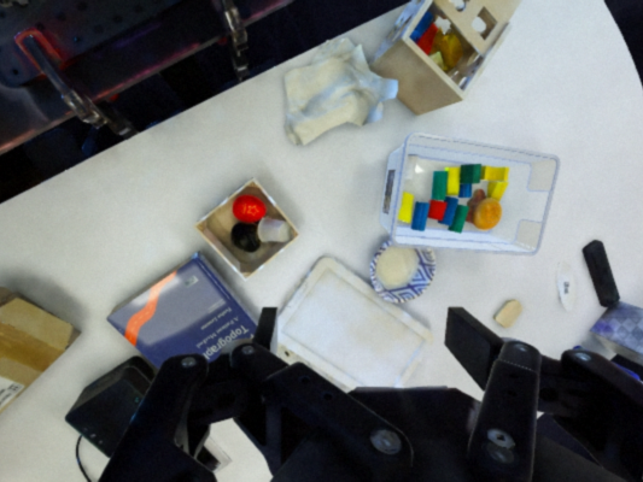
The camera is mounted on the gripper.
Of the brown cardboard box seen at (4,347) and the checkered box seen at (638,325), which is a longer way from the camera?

I'd go with the checkered box.

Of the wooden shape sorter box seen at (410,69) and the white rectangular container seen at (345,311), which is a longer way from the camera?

I'd go with the white rectangular container.

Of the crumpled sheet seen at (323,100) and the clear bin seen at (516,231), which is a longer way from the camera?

I'd go with the clear bin.

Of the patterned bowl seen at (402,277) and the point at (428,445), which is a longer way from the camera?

I'd go with the patterned bowl seen at (402,277).

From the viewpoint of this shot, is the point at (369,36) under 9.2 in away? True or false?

false

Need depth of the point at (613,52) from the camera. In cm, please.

It's roughly 71.2 cm from the lens.

